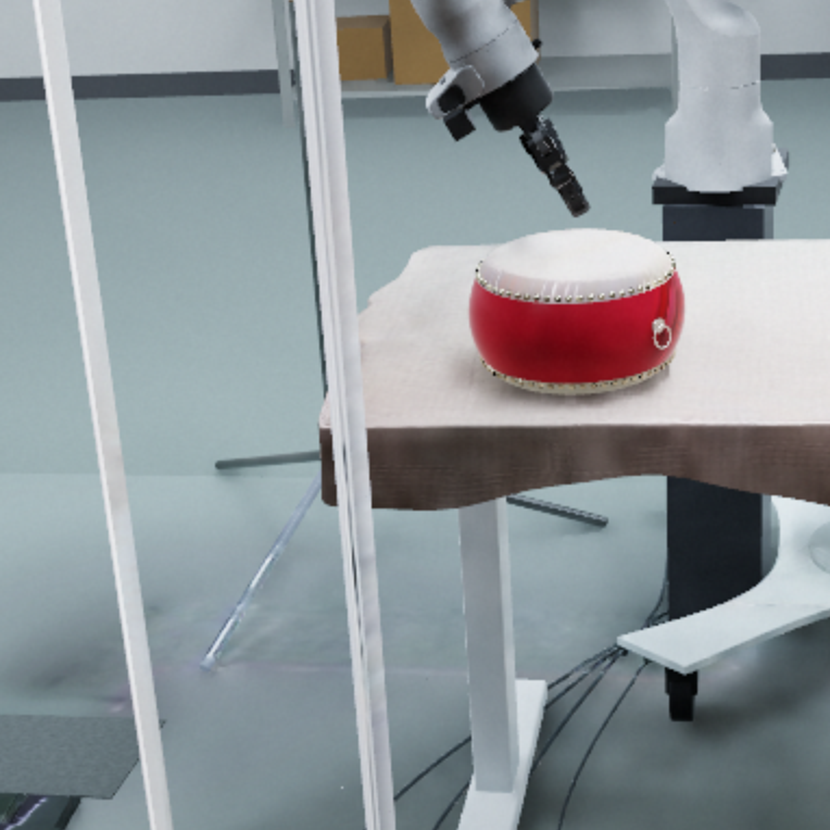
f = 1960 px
[INFO] range the thin pole seen at (216,652) to the drum seen at (585,342) (metres): 1.1
[INFO] nearer of the drum and the thin pole seen at (216,652): drum
[INFO] estimated width of the drum (metres): 0.2
